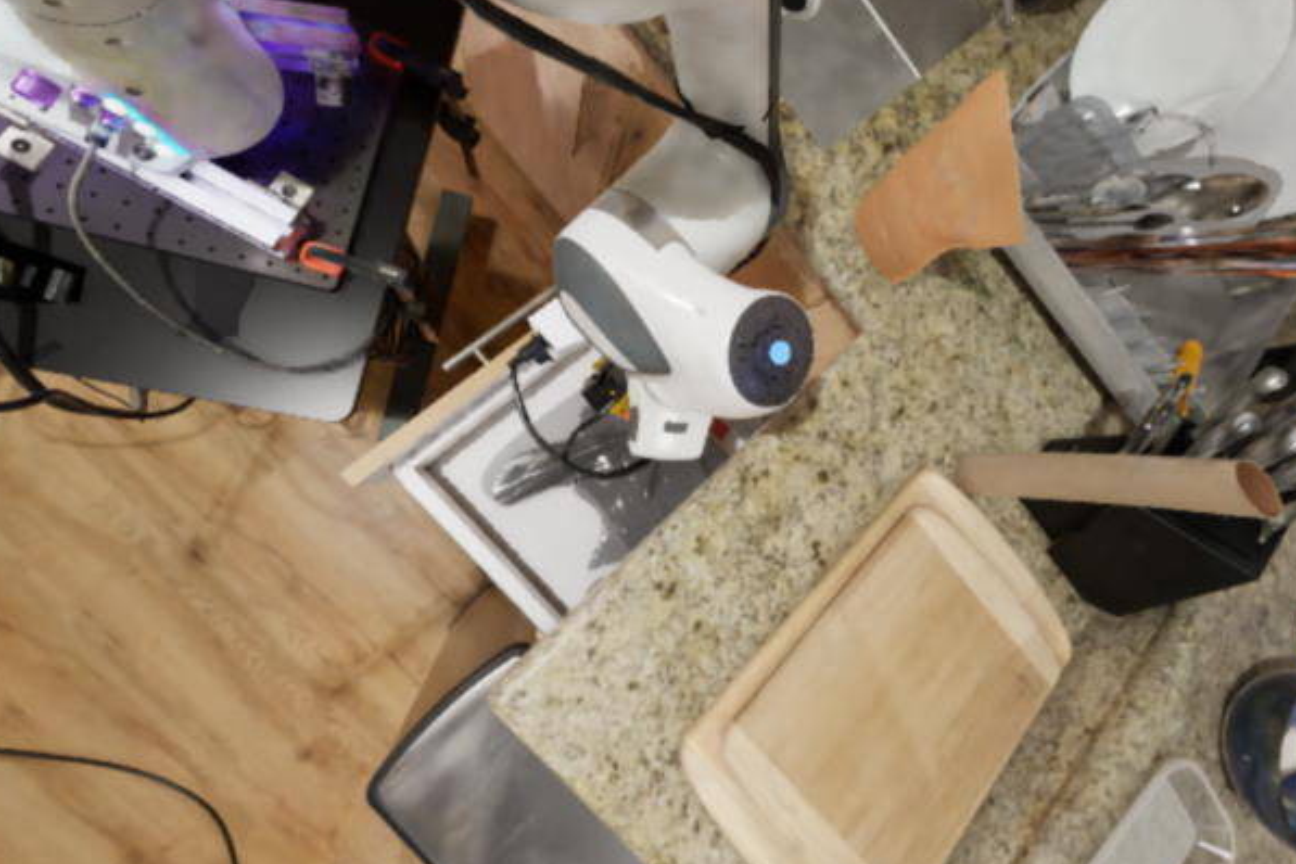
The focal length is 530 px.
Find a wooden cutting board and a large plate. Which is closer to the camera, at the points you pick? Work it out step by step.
Wooden cutting board: at (854, 773), depth ≈ 53.9 cm
Large plate: at (1171, 16), depth ≈ 61.1 cm
Comparison: 53.9 < 61.1
Answer: wooden cutting board
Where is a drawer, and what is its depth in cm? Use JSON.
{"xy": [426, 454], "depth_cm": 54.7}
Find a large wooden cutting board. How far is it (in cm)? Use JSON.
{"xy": [715, 784], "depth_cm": 51.3}
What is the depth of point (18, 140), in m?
0.49
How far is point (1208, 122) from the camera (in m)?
0.56
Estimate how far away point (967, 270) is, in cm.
68.9
